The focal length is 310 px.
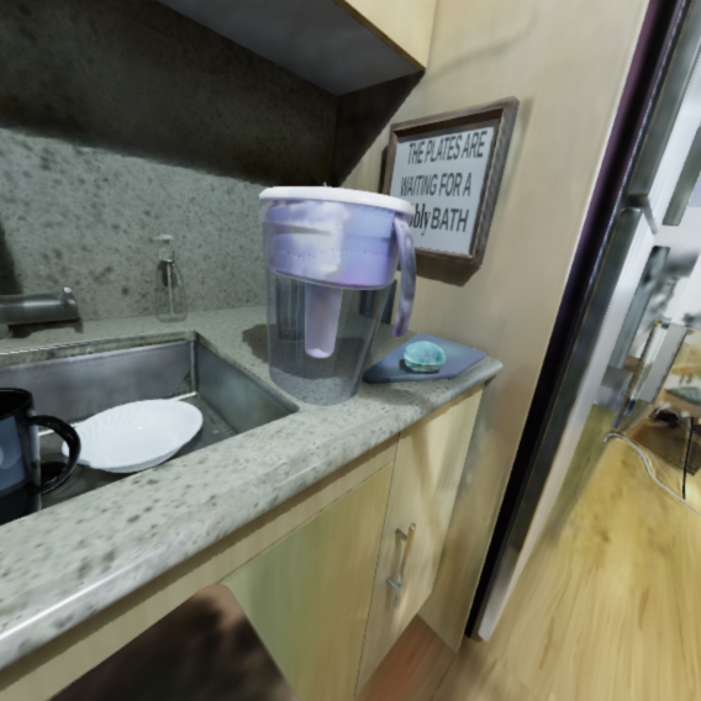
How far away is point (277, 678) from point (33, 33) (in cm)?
85.1

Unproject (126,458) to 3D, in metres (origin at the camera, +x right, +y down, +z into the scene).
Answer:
(-0.348, 0.168, 0.520)

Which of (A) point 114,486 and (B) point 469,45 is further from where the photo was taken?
(B) point 469,45

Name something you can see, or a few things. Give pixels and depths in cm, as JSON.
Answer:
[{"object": "pitcher reservoir", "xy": [370, 273], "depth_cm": 34.1}, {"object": "white dish", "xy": [104, 438], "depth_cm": 54.4}, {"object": "water filter pitcher", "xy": [332, 315], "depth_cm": 36.0}]

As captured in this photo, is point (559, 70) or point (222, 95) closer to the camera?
point (559, 70)

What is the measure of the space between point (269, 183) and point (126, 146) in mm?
301

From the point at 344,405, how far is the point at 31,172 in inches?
25.33

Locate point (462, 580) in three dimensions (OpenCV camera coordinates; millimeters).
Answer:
(305, 611, 848)

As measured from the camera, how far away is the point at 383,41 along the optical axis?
1.904ft

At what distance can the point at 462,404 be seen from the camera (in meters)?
0.635

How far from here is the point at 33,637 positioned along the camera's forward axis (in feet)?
0.629

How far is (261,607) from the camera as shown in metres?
0.375

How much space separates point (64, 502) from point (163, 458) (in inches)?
10.06

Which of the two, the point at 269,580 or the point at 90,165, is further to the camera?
the point at 90,165

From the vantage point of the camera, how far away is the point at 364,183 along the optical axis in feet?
2.746

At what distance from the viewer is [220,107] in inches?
26.61

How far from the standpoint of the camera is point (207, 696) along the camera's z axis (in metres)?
0.169

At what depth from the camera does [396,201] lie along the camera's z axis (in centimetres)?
31.8
